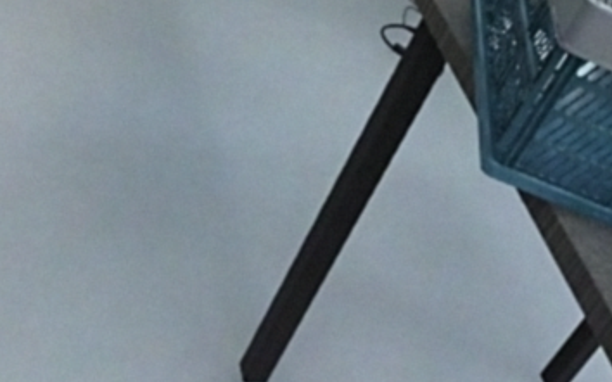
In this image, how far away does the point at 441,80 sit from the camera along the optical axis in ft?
7.231

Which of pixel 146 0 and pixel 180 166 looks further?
pixel 146 0

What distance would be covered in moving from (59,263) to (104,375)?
19.4 cm

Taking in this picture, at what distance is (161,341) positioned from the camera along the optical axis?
1.329 metres

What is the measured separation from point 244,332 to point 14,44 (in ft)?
2.269

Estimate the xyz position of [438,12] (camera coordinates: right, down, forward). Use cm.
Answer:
(12.0, -16.2, 84.2)

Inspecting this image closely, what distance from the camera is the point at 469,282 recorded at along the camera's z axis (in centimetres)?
167.2

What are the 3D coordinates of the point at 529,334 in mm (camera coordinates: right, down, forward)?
(390, 250, 1627)

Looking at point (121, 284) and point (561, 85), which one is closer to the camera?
point (561, 85)

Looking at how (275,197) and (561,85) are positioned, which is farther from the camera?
(275,197)

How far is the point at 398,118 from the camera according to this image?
1043mm

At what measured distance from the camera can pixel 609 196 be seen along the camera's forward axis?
663 mm

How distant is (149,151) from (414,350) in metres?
0.549

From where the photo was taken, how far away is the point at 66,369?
48.96 inches

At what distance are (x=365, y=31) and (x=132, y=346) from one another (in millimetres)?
1164

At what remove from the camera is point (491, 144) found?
2.221 feet

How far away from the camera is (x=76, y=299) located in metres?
1.330
